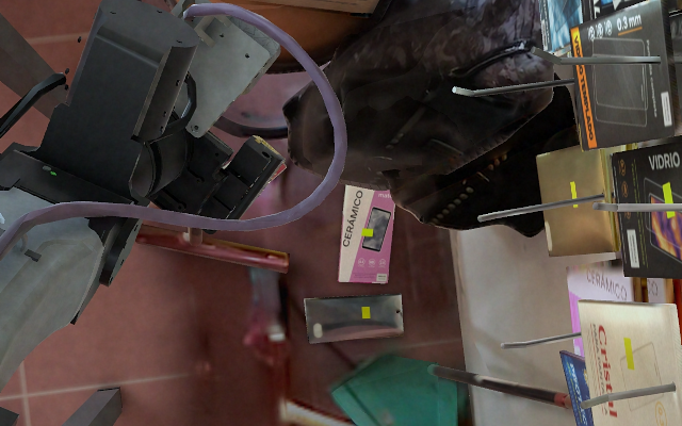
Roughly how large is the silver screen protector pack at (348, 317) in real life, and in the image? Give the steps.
Physical span ≈ 17.5 cm
Edges: (305, 321), (402, 314)
Span in pixels = √((402 − 305)² + (321 − 314)²) = 97 px
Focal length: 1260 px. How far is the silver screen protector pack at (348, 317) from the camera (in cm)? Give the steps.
Depth = focal length × physical span ÷ span in pixels = 1260 × 17.5 ÷ 97 = 227.3 cm
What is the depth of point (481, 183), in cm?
148.8
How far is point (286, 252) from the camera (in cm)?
226.6
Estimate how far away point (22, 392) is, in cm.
221.7
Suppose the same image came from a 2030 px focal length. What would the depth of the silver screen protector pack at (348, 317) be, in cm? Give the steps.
Depth = focal length × physical span ÷ span in pixels = 2030 × 17.5 ÷ 97 = 366.2 cm
